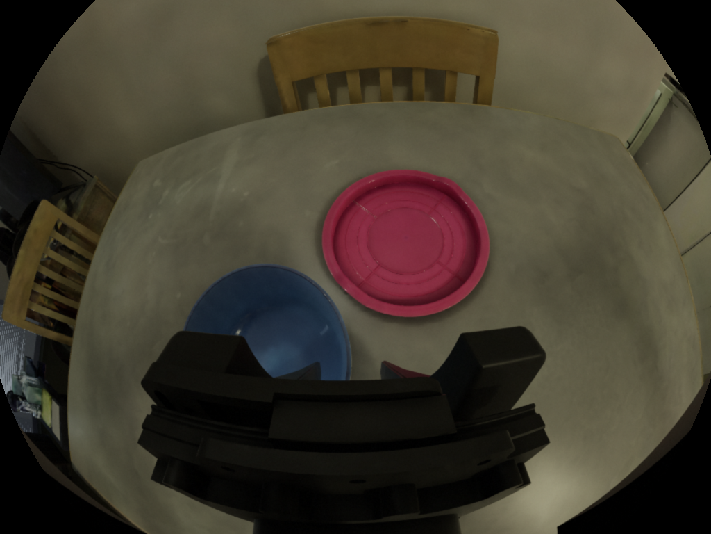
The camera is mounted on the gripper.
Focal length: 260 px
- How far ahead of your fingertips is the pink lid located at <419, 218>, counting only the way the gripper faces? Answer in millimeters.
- About 162 millimeters
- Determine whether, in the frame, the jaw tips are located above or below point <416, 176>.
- Below
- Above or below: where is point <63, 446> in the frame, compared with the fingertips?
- Below
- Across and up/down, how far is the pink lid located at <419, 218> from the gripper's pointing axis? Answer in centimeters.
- 8.0 centimeters to the right; 4.4 centimeters up
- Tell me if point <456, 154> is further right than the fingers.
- Yes
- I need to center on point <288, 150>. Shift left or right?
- Left
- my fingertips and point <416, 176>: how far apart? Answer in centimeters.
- About 22.7 centimeters
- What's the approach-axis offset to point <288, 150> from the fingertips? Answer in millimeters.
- About 297 millimeters
